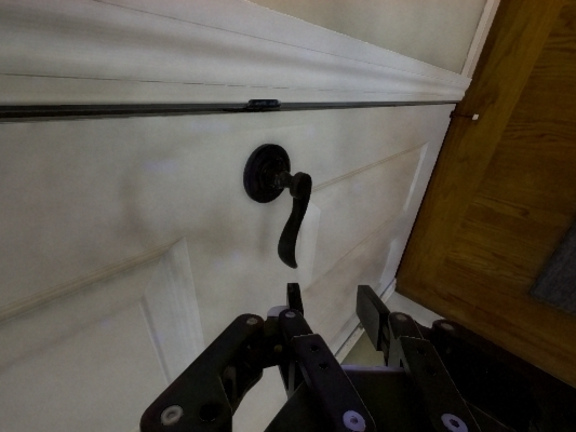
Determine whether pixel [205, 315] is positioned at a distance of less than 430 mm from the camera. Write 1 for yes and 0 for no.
1
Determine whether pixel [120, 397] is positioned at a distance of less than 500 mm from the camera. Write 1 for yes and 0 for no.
1
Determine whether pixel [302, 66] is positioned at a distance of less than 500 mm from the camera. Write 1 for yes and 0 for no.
1
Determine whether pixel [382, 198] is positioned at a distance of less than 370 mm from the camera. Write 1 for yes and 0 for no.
0
